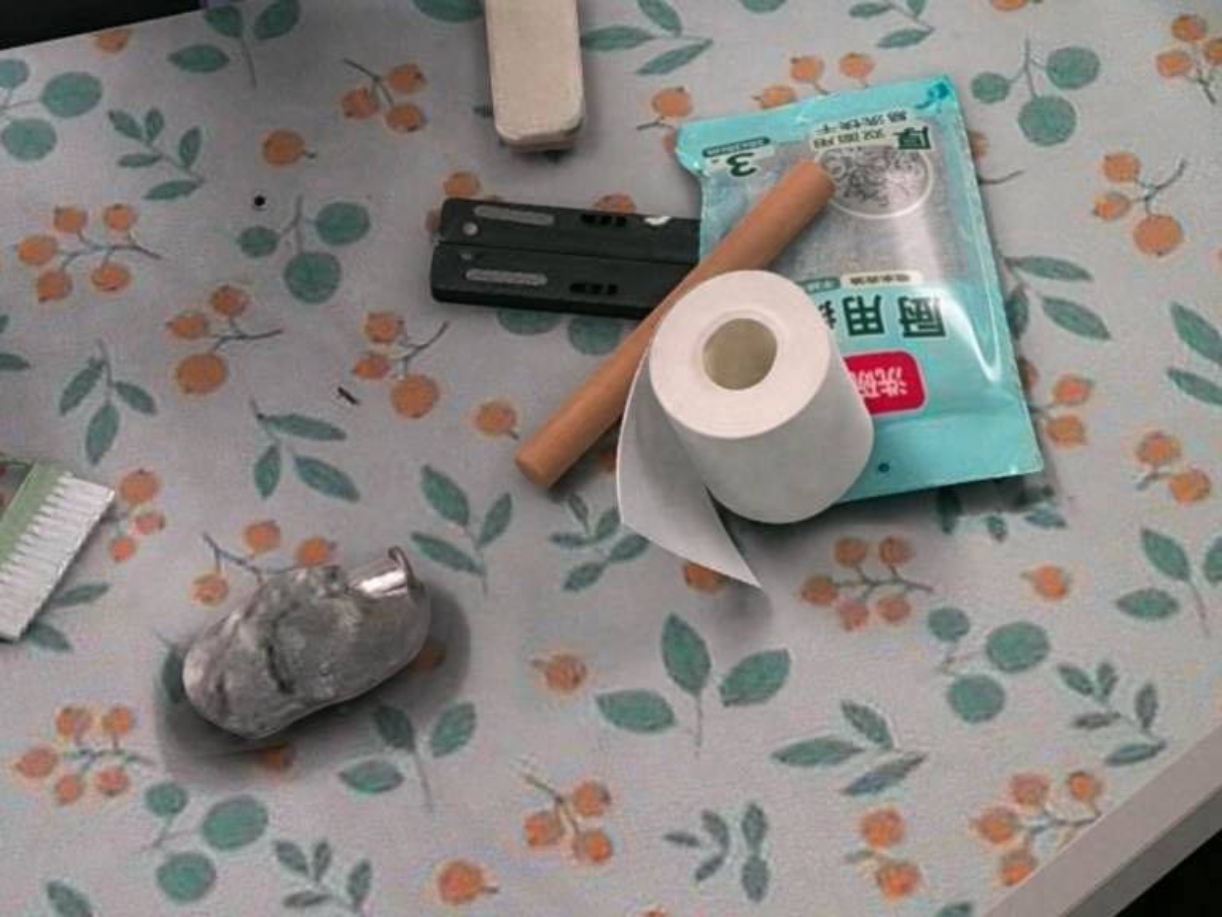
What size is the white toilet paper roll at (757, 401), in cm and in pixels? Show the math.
True size ~ 15.4 cm
Edges: (690, 560), (805, 292)
Size in the image = sqrt((805 - 690)**2 + (560 - 292)**2) = 292 px
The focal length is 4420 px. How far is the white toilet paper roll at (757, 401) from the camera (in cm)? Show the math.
Depth = focal length * true size / size in the image = 4420 * 15.4 / 292 = 233.1 cm
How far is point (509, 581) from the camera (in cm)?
239.6
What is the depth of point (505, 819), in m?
2.33
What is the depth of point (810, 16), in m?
2.57
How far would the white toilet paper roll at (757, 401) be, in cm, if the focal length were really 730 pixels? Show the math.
Depth = focal length * true size / size in the image = 730 * 15.4 / 292 = 38.5 cm
